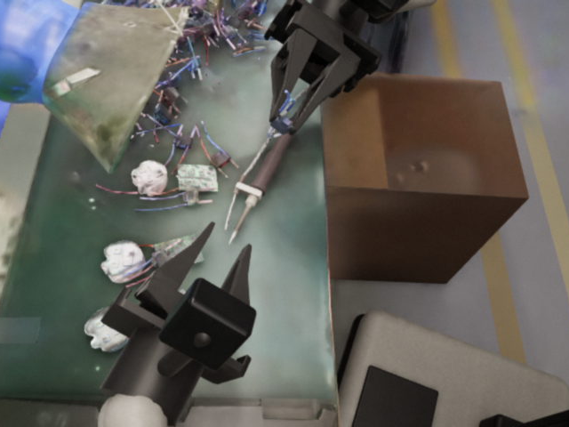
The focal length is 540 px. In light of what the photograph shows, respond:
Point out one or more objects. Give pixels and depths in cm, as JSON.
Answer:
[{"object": "soldering iron", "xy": [265, 170], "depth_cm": 63.4}, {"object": "wired plug", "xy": [282, 128], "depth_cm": 48.0}]

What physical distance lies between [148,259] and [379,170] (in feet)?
1.865

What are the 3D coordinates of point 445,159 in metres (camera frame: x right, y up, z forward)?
(0.320, 0.106, 1.060)

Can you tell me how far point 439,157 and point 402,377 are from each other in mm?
452

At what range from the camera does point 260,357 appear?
21.55 inches

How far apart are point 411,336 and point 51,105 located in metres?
0.918

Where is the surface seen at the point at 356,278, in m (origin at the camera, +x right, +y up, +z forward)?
(0.189, -0.170, 1.402)

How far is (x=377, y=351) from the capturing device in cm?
112.1

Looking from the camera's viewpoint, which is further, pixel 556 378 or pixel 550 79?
pixel 550 79

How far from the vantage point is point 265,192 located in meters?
0.628

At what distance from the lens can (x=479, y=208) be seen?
107.1 centimetres

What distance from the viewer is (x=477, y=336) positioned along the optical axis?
4.493 ft

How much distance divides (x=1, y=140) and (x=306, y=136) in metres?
0.361

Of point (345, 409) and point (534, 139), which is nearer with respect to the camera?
point (345, 409)

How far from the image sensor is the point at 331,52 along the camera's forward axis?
0.481 metres

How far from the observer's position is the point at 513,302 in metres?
1.424

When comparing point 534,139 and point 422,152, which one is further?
point 534,139

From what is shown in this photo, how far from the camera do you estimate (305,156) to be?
67.3 cm
